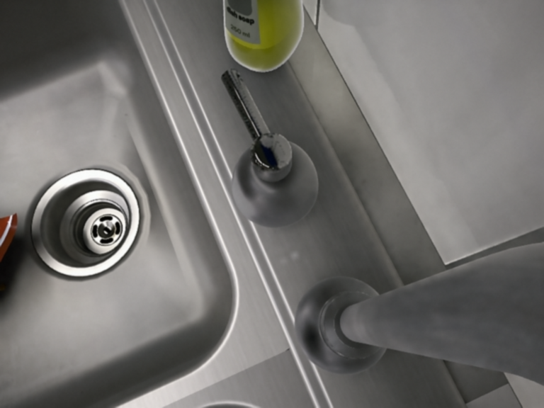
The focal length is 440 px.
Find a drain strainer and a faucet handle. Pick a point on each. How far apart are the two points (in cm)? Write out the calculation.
Drain strainer: pixel (110, 223), depth ≈ 50.0 cm
Faucet handle: pixel (273, 165), depth ≈ 23.7 cm
Difference in the image plane ≈ 19.1 cm
Depth difference = 50.0 - 23.7 = 26.3 cm
Distance = √(difference in the image plane² + depth difference²) = √(19.1² + 26.3²) = 32.5 cm
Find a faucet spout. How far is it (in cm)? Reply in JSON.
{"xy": [484, 296], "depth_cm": 5.5}
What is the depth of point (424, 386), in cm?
26.5
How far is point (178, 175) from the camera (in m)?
0.43
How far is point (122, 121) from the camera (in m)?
0.47
